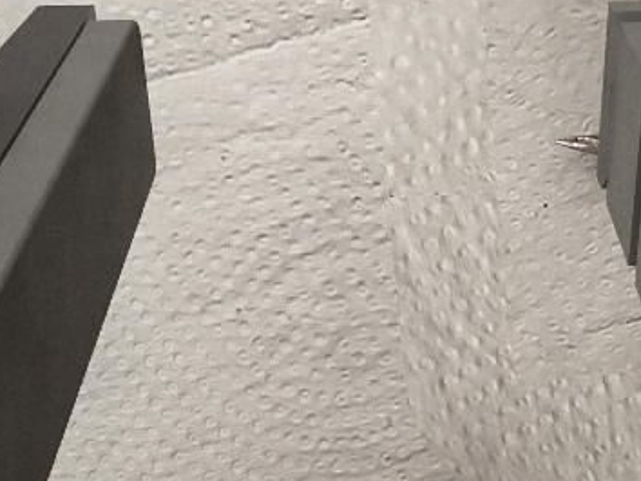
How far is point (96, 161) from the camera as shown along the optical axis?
0.066 m

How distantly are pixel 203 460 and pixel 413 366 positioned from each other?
34 millimetres

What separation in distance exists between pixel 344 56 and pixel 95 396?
62 mm

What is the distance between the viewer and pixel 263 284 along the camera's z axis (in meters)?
0.181

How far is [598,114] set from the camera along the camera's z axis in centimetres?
17.7

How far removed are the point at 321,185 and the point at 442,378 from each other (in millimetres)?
33

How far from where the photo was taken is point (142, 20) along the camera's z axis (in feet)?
0.592

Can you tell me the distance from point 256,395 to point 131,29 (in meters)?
0.112

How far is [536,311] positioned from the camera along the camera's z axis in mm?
180

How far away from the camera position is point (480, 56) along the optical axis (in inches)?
6.98

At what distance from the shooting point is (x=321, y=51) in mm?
179

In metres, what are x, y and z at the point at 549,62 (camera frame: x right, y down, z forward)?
(0.033, -0.026, 0.177)

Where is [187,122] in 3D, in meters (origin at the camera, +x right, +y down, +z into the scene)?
(-0.019, -0.017, 0.181)

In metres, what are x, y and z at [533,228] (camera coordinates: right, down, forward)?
(0.031, -0.002, 0.179)

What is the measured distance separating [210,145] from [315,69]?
0.019 meters

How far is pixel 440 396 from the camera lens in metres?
0.182

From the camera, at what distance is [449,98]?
0.178m
